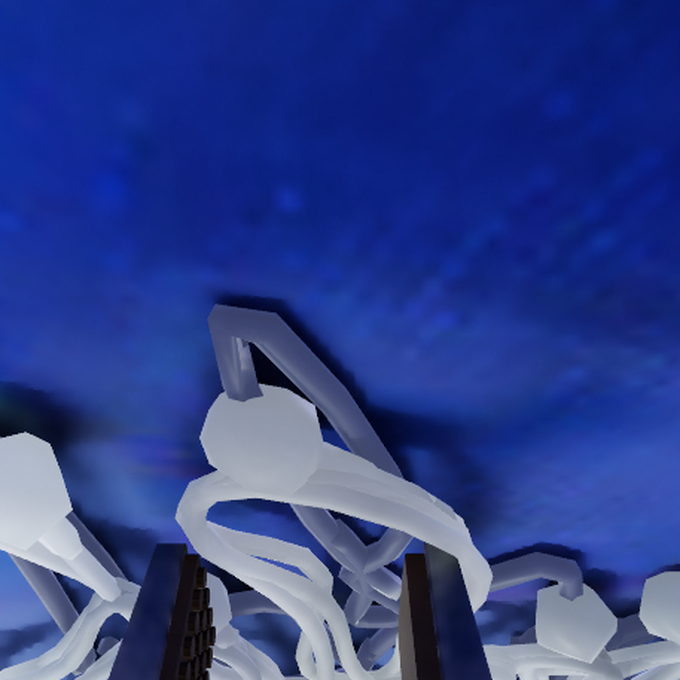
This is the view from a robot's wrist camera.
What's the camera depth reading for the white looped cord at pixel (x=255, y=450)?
Approx. 9.3cm.
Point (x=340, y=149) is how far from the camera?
Approx. 7.3cm.
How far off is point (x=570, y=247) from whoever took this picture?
Approx. 8.2cm.
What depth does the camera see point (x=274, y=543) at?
Approx. 12.0cm.
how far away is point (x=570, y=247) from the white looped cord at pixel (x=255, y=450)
Approx. 4.5cm.
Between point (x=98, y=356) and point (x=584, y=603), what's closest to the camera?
Point (x=98, y=356).
